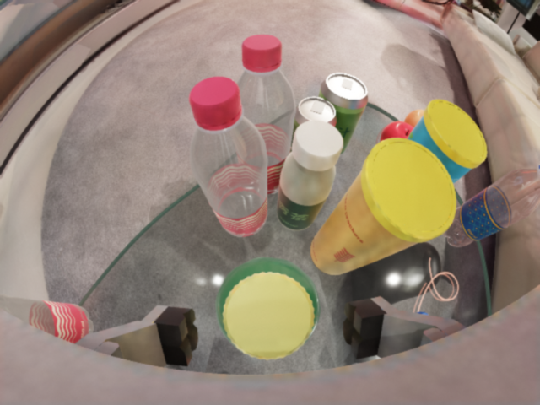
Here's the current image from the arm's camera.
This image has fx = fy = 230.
1. Depth reading at the spot at pixel (94, 195)?
Options: 120cm | 76cm
76cm
2. If I'm looking through this camera, how far away is the spot at pixel (79, 99)?
Options: 50cm | 102cm
102cm
3. Of the two, the spot at pixel (132, 137) and the clear bottle at (220, 125), which is closest to the camera?
Options: the clear bottle at (220, 125) | the spot at pixel (132, 137)
the clear bottle at (220, 125)
4. camera-to-small bottle at (321, 139) minus camera-to-spot at pixel (391, 241)?
Options: 2cm | 4cm
4cm
